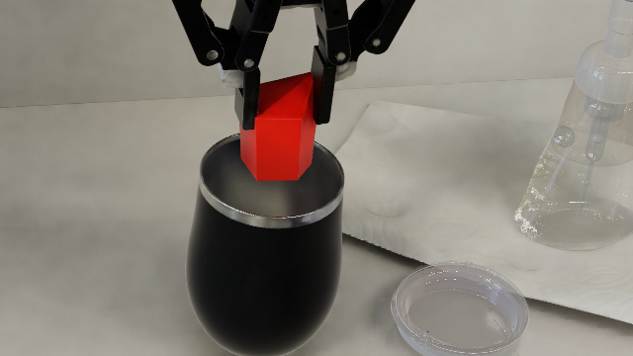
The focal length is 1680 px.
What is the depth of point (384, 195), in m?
1.091
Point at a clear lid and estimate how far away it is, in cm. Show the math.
Pixel: (458, 301)
Edges: (390, 308), (527, 308)
Size in pixels = 527 − 390 = 137 px
Actual size ≈ 8.2 cm
Depth = focal length × actual size / size in pixels = 1680 × 8.2 / 137 = 100.6 cm
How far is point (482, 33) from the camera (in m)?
1.191
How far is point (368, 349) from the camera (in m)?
0.980
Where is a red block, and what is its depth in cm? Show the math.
Pixel: (272, 133)
Edges: (275, 80), (280, 180)
Size in pixels = √((280 − 275)² + (180 − 80)²) = 100 px
Actual size ≈ 5.3 cm
Depth = focal length × actual size / size in pixels = 1680 × 5.3 / 100 = 89.0 cm
